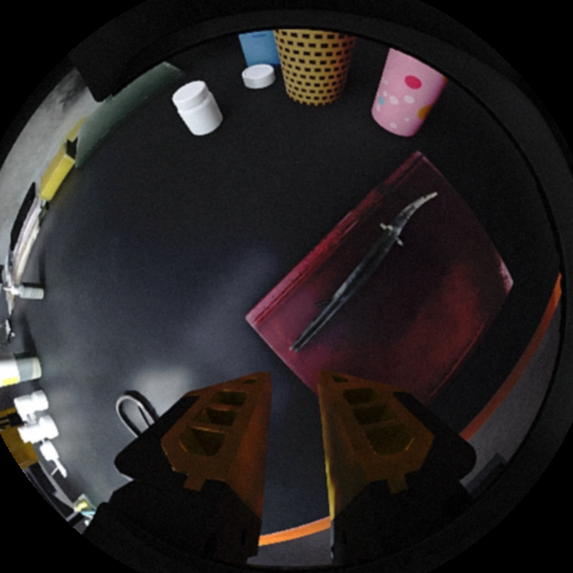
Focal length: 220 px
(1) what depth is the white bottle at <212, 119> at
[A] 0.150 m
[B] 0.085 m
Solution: [A]
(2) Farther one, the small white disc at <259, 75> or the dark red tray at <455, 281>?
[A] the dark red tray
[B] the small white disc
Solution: [B]
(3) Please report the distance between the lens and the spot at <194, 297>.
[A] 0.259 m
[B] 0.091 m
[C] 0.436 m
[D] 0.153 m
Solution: [D]
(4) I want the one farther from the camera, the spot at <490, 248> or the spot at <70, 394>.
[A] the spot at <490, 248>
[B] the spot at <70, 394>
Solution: [B]
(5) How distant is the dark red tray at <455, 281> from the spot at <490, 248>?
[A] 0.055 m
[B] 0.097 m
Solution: [A]
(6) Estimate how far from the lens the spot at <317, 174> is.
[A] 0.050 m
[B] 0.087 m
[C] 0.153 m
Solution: [C]
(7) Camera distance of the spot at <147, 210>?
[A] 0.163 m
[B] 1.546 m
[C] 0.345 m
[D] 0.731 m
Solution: [A]
